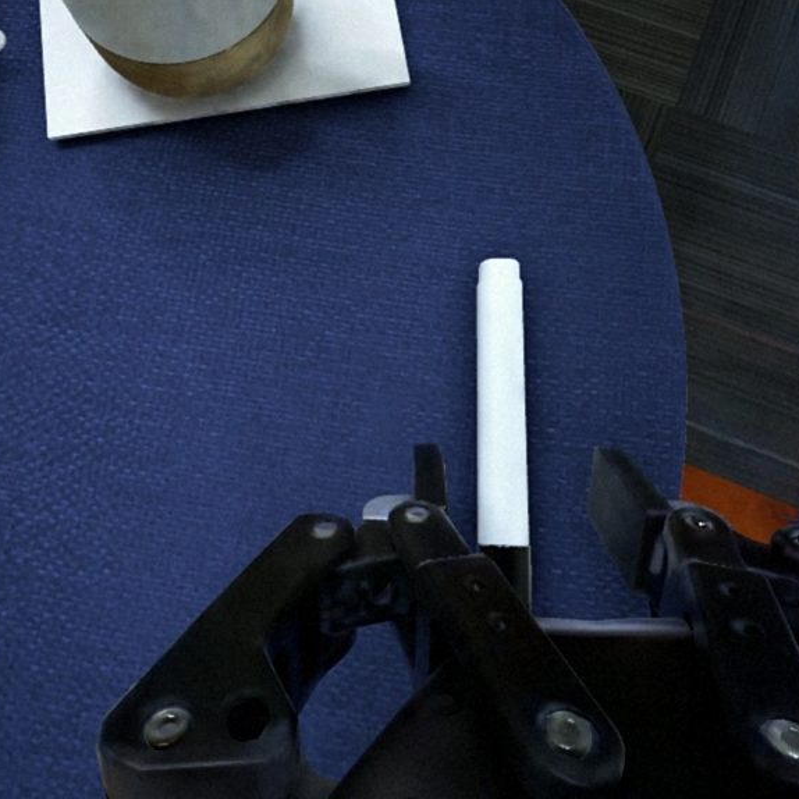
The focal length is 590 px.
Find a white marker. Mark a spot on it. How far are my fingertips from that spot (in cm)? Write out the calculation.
Where the fingertips would meet: pixel (513, 473), depth ≈ 16.8 cm
White marker: pixel (492, 500), depth ≈ 20.5 cm
Ahead = object depth − fingertip depth = 20.5 − 16.8 = 3.7 cm
Right of the fingertips ≈ 0.1 cm
Down from the fingertips ≈ 1.4 cm
Distance = √(ahead² + right² + down²) = √(3.7² + 0.1² + 1.4²) = 4.0 cm
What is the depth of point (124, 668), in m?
0.215
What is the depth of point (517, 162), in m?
0.248
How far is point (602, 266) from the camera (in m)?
0.239
